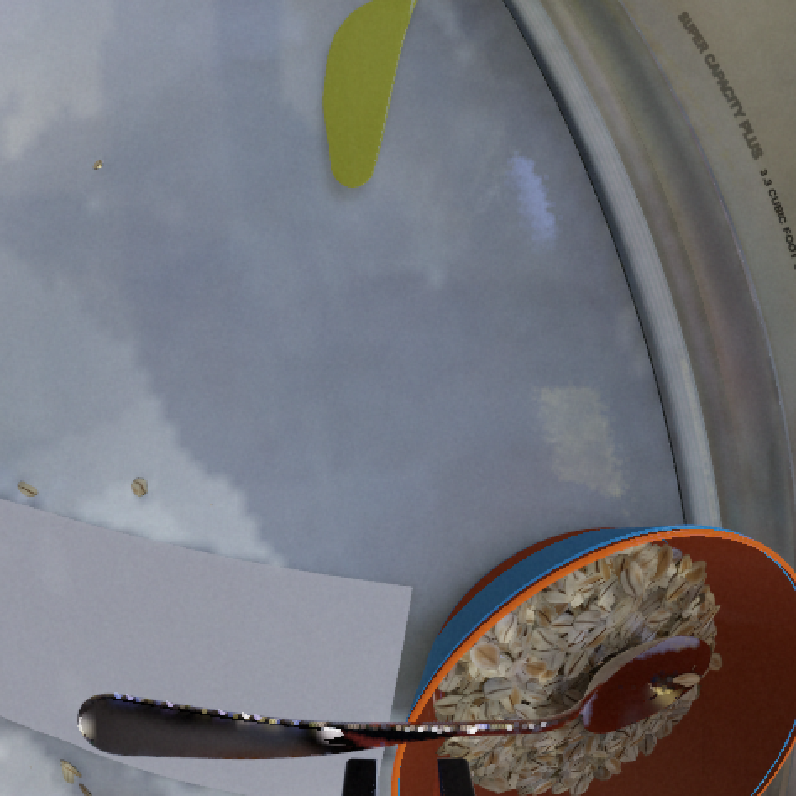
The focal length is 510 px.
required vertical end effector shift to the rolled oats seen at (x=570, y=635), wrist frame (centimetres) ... up by 3
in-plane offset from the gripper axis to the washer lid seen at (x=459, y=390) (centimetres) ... right by 2; up by 9
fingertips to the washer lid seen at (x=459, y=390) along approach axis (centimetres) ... 5
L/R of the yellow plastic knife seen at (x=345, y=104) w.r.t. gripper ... left
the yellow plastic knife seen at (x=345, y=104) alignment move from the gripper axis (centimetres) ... left by 2; up by 18
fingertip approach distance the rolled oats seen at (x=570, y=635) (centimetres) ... 3
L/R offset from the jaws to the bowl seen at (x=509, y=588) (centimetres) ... right by 2
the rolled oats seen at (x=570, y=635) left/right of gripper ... right
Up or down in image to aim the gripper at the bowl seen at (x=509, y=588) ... up
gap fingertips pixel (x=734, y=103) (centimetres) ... 20
